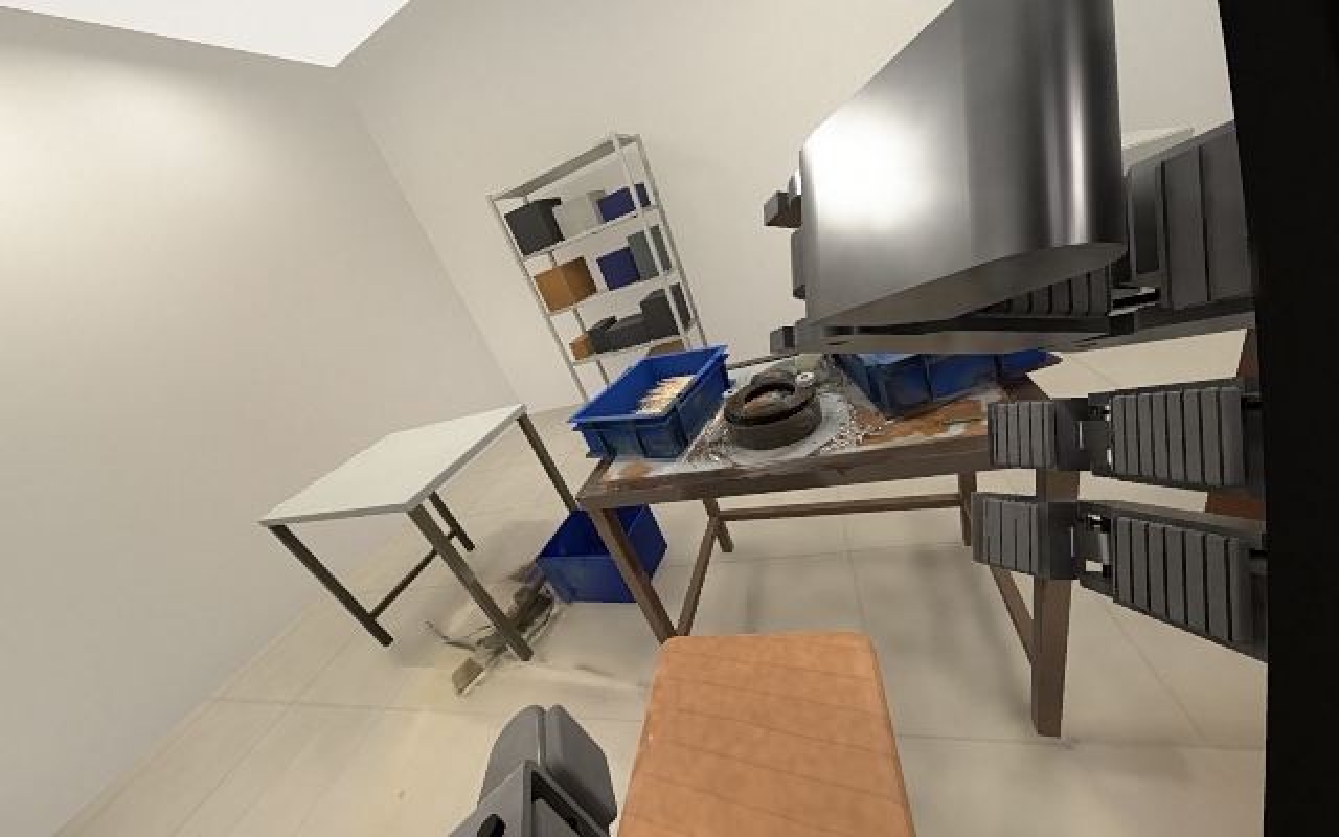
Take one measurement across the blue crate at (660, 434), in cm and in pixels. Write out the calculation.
True size ≈ 45.5 cm
Edge pixels: (599, 458), (725, 353)
Apparent size = √((725 - 599)² + (458 - 353)²) = 164 px
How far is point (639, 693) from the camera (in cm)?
135.7
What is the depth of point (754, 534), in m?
1.795
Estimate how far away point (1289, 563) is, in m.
0.012
